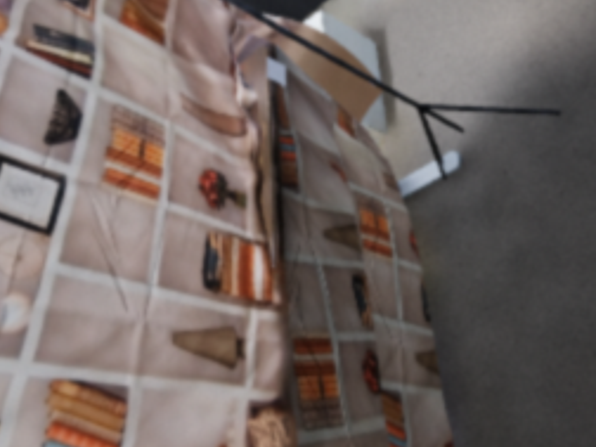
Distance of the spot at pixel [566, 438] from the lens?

1.48 meters

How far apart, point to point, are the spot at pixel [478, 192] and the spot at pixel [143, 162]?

1.17 meters

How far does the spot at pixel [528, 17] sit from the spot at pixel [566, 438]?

1.35 meters

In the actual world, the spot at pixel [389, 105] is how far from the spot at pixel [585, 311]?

1.19 meters

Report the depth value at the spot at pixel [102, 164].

1.06 meters

